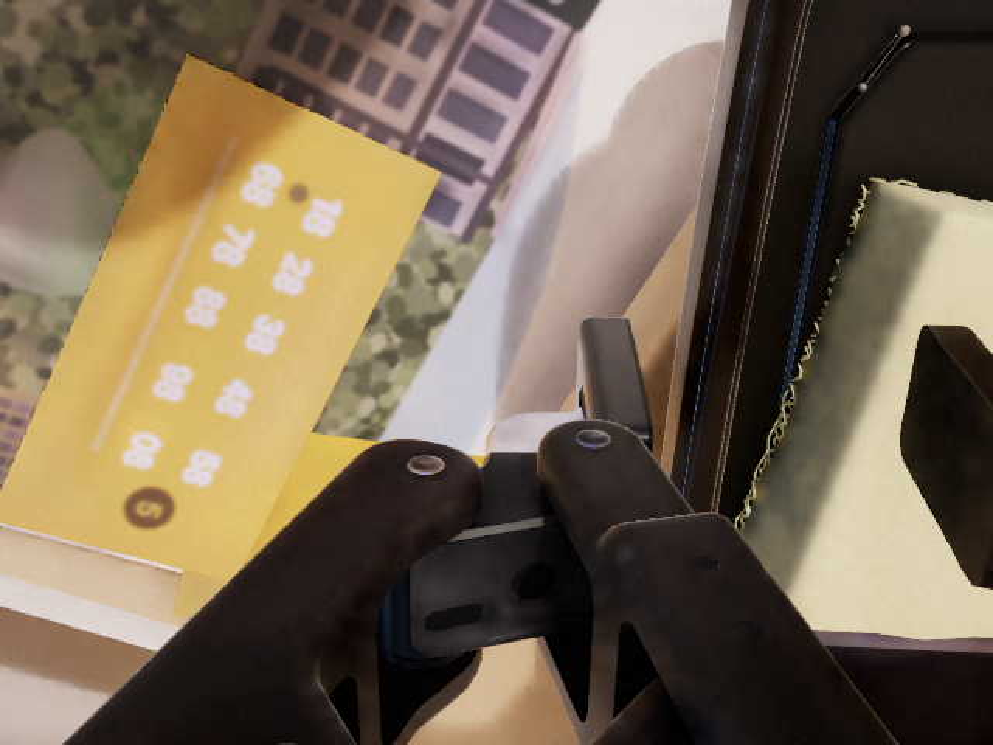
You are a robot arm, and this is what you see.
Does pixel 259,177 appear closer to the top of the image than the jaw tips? yes
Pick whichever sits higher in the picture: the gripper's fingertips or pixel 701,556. the gripper's fingertips
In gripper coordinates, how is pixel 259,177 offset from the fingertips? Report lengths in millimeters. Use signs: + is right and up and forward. [-86, 16, 46]
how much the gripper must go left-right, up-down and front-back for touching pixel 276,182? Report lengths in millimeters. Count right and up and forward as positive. [-83, 15, 47]
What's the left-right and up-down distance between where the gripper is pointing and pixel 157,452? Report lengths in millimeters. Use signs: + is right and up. [-110, -38]
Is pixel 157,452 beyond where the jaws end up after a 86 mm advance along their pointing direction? no
